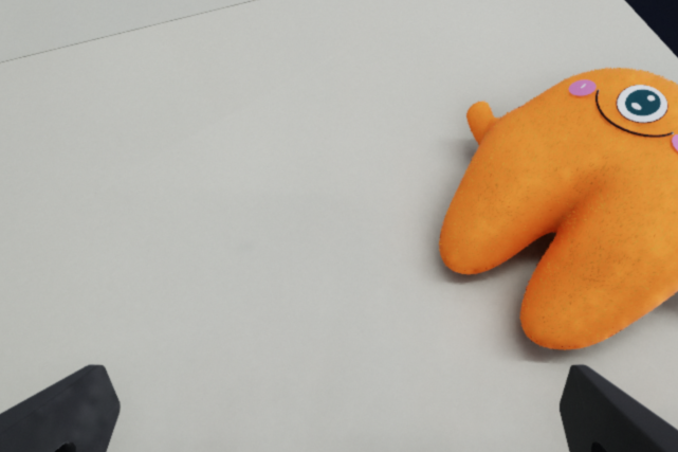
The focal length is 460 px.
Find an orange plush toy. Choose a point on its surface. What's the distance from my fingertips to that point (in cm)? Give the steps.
Where the fingertips would meet: at (339, 385), depth: about 10.0 cm
Orange plush toy: at (609, 150), depth: about 14.8 cm
Ahead = object depth - fingertip depth = 14.8 - 10.0 = 4.8 cm
Right of the fingertips: about 8.4 cm
Down from the fingertips: about -6.0 cm
Straight-line distance = sqrt(ahead^2 + right^2 + down^2) = sqrt(4.8^2 + 8.4^2 + (-6.0)^2) = 11.4 cm
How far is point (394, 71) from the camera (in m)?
0.227
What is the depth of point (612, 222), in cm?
14.1
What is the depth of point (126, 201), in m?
0.193
